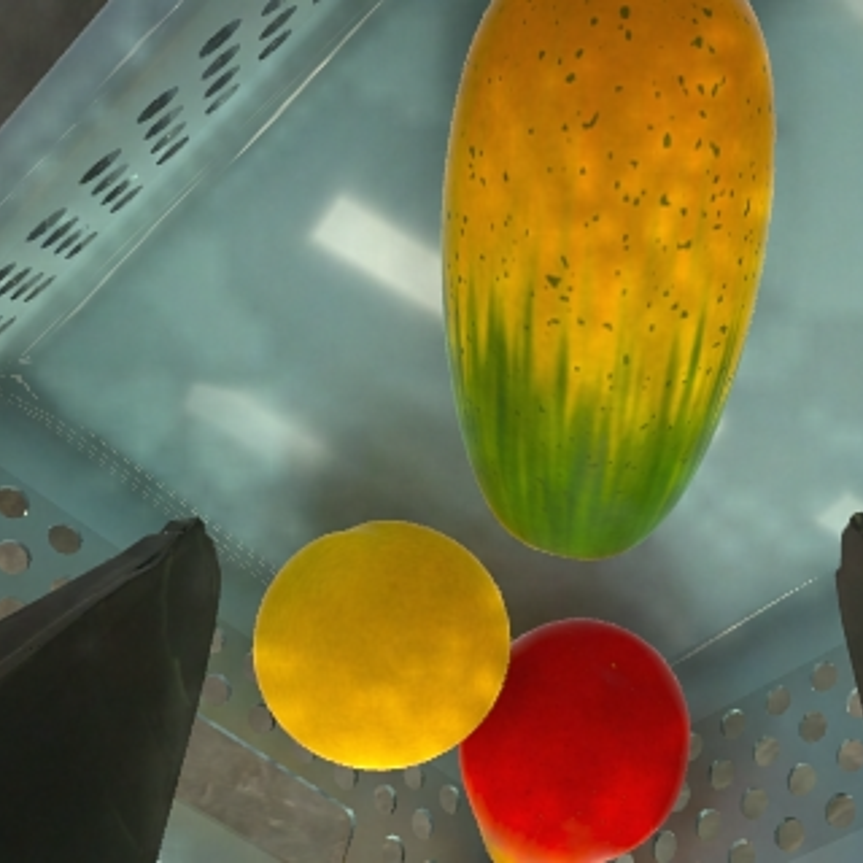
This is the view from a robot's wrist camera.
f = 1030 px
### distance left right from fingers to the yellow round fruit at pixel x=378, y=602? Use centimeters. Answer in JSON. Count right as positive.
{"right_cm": -3.3}

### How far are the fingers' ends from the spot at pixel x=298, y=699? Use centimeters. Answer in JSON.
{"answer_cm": 11.2}

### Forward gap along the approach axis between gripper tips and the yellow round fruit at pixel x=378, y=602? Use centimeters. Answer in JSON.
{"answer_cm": 3.1}

